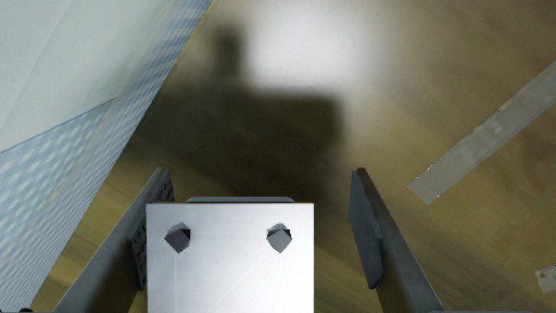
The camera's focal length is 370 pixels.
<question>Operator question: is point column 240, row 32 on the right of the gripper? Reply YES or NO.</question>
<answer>NO</answer>
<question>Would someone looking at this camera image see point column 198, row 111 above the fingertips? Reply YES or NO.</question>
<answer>YES</answer>
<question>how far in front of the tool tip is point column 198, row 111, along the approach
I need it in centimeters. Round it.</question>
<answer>approximately 12cm</answer>
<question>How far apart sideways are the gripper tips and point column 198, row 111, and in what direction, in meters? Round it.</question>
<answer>left by 0.05m</answer>
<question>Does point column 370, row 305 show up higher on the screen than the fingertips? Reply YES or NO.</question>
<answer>NO</answer>
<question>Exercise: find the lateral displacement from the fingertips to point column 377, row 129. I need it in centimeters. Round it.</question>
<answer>right by 9cm</answer>
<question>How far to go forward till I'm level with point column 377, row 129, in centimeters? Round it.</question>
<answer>approximately 12cm</answer>
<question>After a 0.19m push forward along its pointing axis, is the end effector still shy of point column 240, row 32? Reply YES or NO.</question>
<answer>NO</answer>
